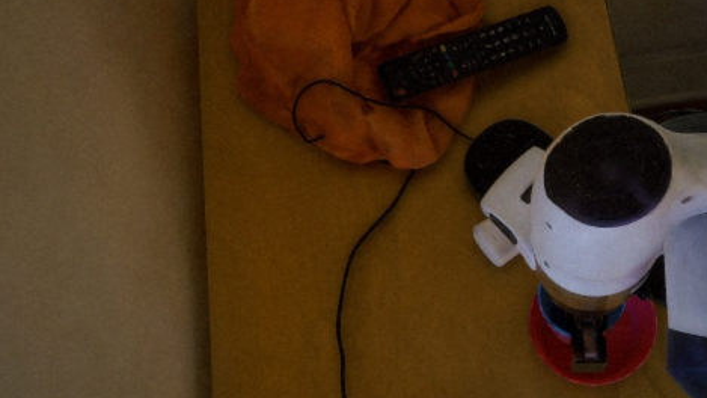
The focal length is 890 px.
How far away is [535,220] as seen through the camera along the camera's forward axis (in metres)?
0.55

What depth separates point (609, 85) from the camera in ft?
3.15

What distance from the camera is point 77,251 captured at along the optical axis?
754mm

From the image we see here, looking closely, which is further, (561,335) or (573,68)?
(573,68)

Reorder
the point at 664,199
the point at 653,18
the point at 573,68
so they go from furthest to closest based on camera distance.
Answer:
1. the point at 653,18
2. the point at 573,68
3. the point at 664,199

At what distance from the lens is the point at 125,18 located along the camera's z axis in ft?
3.14

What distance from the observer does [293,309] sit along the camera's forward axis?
948 millimetres

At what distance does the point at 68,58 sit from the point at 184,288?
0.962 ft

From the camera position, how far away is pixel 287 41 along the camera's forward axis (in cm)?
90.3

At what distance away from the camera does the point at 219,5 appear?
3.606 ft

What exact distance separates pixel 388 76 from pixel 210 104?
0.23 m

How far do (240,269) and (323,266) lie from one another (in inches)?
3.67

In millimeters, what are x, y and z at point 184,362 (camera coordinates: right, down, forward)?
(-178, 173, 943)

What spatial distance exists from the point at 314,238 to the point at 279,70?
0.607 ft

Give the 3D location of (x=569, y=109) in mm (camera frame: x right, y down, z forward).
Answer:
(235, -98, 961)

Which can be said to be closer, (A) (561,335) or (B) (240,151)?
(A) (561,335)

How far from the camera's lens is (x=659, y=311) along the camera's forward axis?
2.849 feet

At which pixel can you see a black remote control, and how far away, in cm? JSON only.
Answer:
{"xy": [475, 58], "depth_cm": 96.2}
